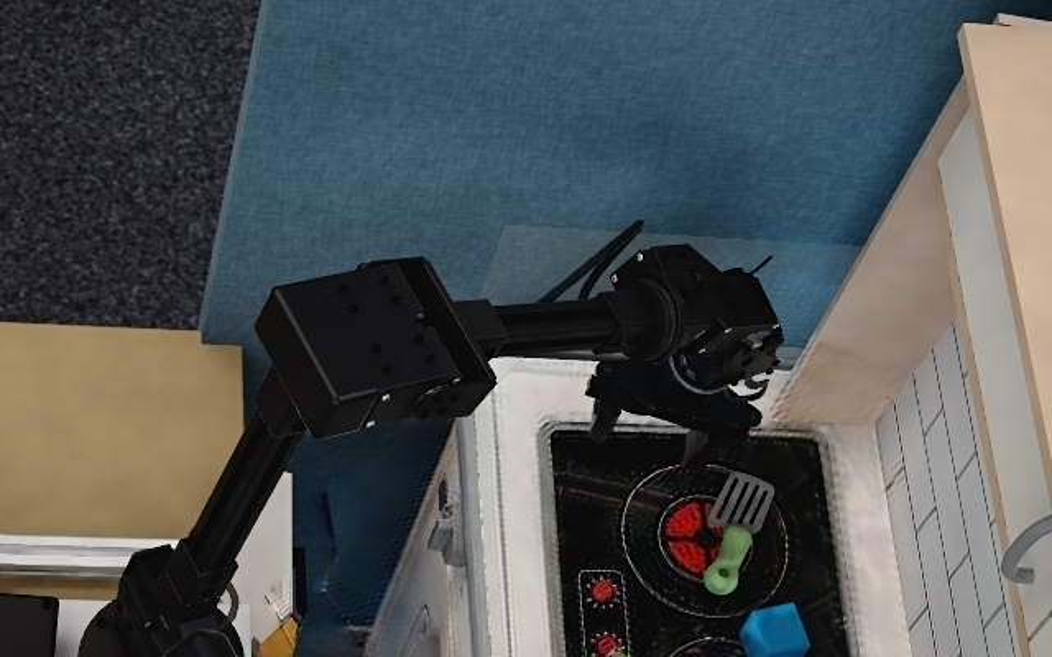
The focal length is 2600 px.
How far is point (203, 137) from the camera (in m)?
2.368
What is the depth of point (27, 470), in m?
1.590
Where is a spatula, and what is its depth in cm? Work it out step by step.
Pixel: (733, 542)
Endpoints: (706, 523), (751, 542)
Size in pixels = sqrt((751 - 706)^2 + (542 - 523)^2) = 49 px
Real size: about 3.0 cm
Distance = focal length * real size / size in pixels = 2600 * 3.0 / 49 = 159.2 cm
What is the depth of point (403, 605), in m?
1.895
